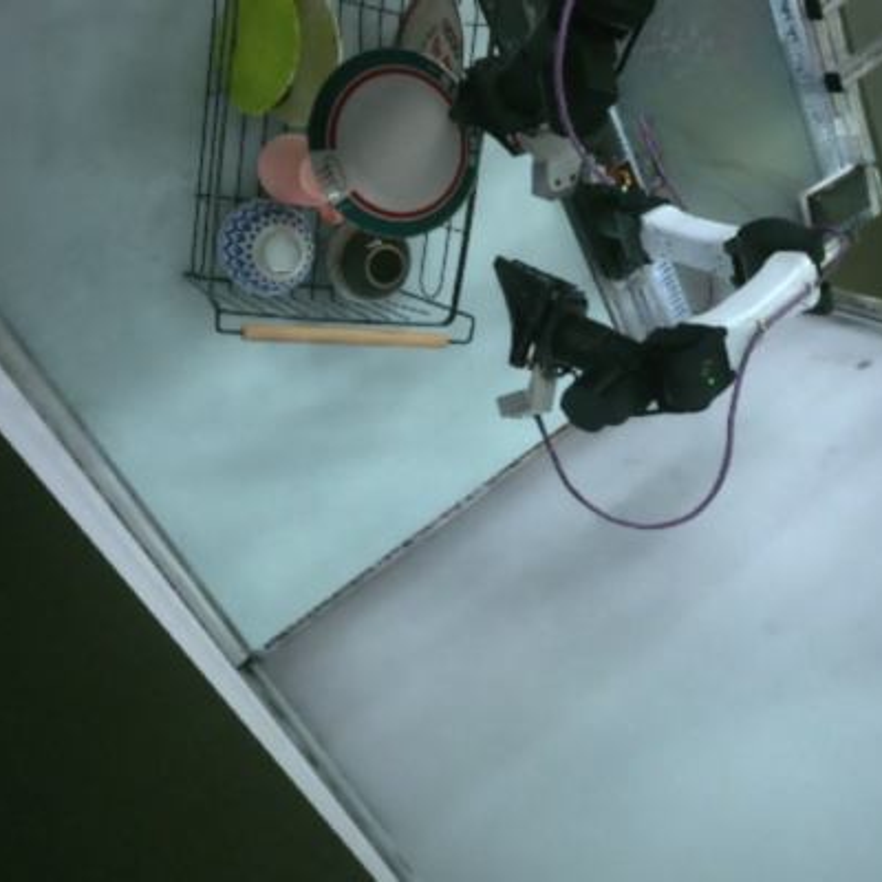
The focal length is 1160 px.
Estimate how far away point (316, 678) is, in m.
1.583
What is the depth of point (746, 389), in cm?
177.6
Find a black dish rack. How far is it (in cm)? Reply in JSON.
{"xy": [283, 336], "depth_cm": 128.8}
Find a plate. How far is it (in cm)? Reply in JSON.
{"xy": [402, 93], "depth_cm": 125.3}
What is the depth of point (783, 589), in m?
1.393
